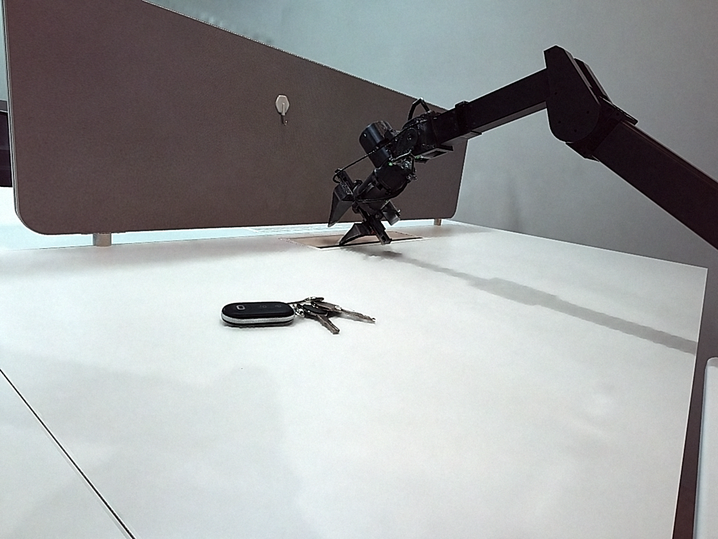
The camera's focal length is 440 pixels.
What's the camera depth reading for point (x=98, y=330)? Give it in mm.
362
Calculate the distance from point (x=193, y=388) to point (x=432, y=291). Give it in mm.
383
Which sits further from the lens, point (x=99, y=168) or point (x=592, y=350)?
point (x=99, y=168)
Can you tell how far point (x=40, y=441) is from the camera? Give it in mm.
227
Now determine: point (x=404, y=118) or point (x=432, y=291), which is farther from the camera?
point (x=404, y=118)
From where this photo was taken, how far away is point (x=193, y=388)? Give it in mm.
293
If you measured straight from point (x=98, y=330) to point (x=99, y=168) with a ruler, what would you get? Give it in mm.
345
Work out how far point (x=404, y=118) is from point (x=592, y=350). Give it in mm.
834
